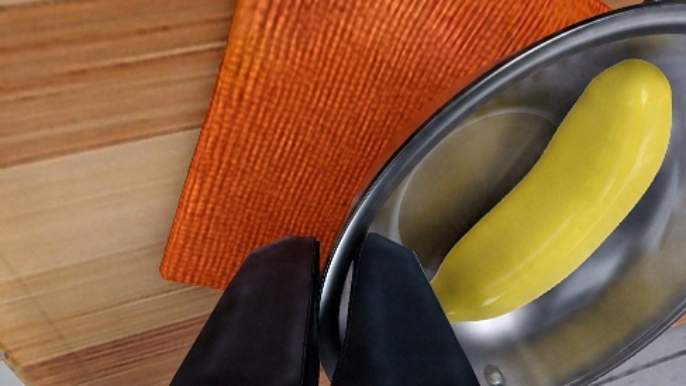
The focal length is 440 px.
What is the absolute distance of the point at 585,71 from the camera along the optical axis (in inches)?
3.48

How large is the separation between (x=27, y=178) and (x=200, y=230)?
40 millimetres

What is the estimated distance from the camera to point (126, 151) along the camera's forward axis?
10.4 cm

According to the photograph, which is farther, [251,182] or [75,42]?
[251,182]

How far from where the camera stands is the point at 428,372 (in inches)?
2.08

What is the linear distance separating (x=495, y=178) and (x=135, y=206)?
90 mm

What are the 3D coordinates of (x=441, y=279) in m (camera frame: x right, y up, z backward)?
(0.024, -0.021, -0.103)

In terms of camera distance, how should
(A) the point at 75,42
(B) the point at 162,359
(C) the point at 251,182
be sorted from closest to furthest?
1. (A) the point at 75,42
2. (C) the point at 251,182
3. (B) the point at 162,359

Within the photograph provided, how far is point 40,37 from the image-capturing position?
0.088 metres

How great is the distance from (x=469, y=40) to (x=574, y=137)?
0.125ft

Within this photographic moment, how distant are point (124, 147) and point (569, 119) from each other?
98 millimetres

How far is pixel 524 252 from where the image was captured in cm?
9.3

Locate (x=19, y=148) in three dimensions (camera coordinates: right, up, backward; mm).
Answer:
(-72, 10, -96)

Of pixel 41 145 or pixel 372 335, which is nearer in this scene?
pixel 372 335

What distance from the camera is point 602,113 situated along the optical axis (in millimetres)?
80

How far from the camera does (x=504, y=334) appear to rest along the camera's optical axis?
122mm

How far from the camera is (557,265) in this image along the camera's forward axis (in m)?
0.093
